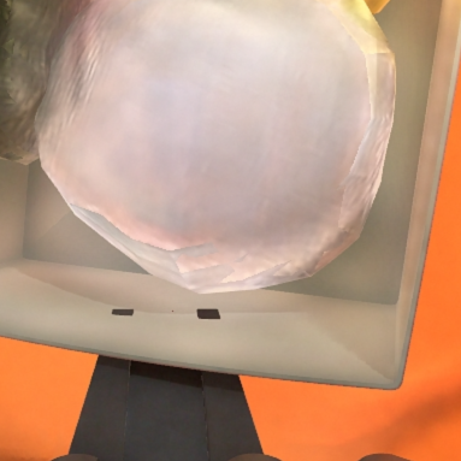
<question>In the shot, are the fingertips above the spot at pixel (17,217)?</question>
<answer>no</answer>
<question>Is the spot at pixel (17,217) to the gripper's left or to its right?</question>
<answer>left</answer>
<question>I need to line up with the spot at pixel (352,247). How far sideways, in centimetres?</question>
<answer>right 4.3 centimetres</answer>
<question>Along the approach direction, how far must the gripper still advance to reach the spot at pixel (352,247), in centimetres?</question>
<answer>1.9 centimetres</answer>
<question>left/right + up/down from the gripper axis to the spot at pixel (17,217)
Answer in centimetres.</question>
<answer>left 3.9 centimetres; up 1.6 centimetres</answer>
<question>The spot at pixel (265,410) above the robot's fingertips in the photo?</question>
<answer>no</answer>
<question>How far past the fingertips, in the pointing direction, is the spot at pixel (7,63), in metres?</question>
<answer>0.015 metres</answer>
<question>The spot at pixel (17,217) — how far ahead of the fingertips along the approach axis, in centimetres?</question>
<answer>4.7 centimetres</answer>
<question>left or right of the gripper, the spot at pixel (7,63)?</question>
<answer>left</answer>
